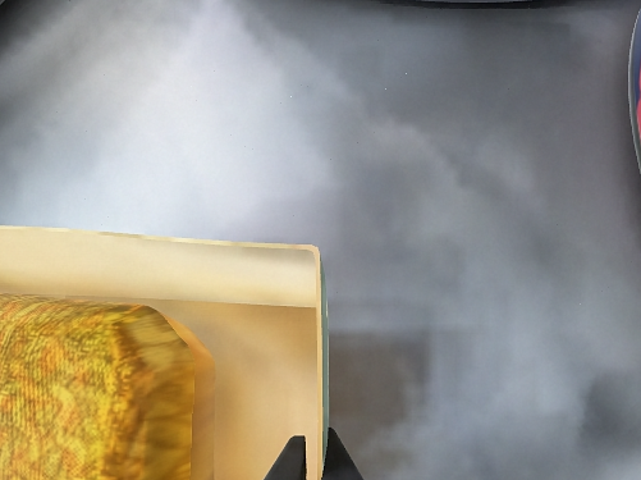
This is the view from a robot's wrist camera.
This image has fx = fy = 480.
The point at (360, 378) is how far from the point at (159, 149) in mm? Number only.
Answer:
151
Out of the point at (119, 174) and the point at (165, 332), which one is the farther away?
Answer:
point at (119, 174)
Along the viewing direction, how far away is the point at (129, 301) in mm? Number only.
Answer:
157
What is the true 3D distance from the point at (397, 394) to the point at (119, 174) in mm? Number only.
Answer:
177
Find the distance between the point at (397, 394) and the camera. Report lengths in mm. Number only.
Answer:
195
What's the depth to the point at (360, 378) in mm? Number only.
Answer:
199
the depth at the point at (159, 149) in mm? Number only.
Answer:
237
